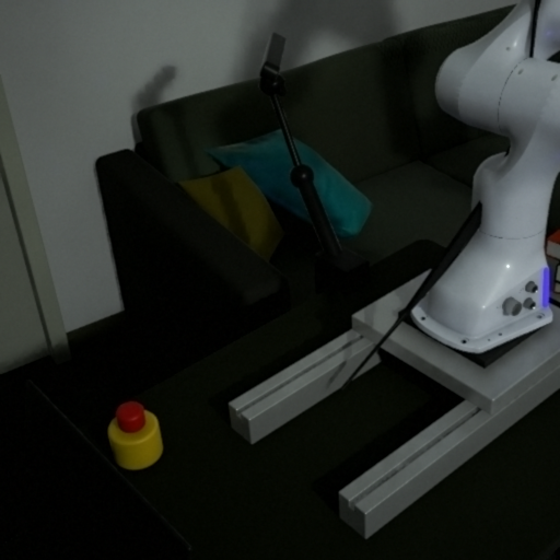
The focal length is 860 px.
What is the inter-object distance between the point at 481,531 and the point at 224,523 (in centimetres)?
33.4

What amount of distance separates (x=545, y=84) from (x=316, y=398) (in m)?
0.56

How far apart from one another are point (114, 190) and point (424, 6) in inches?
46.94

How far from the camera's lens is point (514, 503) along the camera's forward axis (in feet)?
3.73

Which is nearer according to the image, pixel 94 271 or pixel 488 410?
pixel 488 410

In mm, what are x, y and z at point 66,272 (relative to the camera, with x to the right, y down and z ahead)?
(-610, -20, 2454)

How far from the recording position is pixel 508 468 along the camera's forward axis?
1.19m

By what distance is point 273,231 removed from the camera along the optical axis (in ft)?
7.00

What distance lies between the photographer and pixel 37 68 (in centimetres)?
214.3

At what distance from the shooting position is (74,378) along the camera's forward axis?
2.50 meters

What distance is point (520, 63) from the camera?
1140mm

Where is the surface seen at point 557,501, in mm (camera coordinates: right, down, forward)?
(366, 292, 1136)

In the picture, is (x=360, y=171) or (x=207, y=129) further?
(x=360, y=171)

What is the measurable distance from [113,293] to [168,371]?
1.085ft

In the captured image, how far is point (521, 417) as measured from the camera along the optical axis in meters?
1.26

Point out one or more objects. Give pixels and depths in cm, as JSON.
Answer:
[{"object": "emergency stop button", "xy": [127, 441], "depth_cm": 120.0}]

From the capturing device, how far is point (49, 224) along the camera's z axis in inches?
92.80

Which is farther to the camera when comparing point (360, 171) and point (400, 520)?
point (360, 171)
